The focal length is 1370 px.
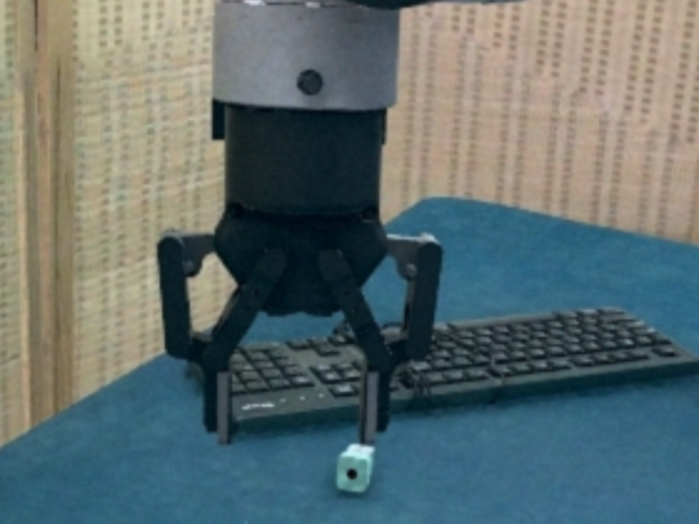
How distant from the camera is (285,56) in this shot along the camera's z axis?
60.8 centimetres

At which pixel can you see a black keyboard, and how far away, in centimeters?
(547,360), 120.3 centimeters

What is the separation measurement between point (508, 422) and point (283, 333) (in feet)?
0.840

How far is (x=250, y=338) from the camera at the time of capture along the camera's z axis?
1.259 metres

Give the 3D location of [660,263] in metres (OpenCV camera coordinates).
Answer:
(0.354, 0.002, 1.540)

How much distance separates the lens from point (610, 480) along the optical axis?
1033 millimetres

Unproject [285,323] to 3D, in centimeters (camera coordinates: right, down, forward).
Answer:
(-6.0, 5.8, 129.9)

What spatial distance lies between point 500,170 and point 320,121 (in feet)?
3.874

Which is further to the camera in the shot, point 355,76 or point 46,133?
point 46,133

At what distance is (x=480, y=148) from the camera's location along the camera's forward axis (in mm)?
1788

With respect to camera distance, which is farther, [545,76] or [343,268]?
[545,76]

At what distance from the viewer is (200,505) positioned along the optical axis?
0.965m

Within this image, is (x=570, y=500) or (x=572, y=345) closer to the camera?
(x=570, y=500)

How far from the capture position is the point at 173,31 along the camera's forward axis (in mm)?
1570

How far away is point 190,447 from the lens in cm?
104.7

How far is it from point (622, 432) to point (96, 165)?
0.700 metres

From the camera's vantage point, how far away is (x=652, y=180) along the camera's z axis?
167.2 centimetres

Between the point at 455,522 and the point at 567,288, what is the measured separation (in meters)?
0.529
